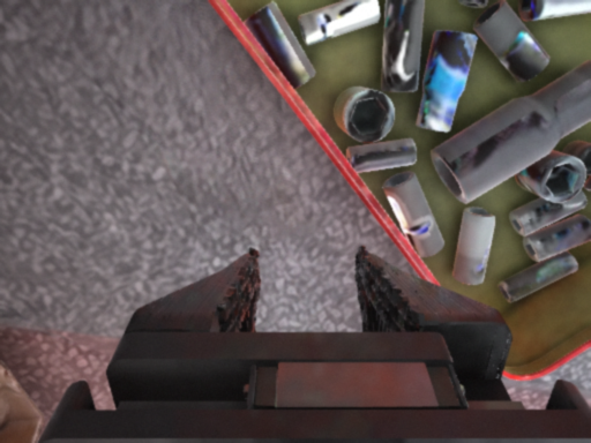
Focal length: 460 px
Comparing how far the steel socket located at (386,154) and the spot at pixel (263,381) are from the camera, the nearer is the spot at pixel (263,381).
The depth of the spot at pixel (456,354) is 4 inches.
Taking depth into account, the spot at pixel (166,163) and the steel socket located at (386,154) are 5 inches apart.
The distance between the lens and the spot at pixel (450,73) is 9 inches.
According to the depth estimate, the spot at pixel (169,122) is 10 inches from the camera.
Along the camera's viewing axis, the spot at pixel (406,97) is 10 inches out.
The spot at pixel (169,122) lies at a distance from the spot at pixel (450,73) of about 6 inches.
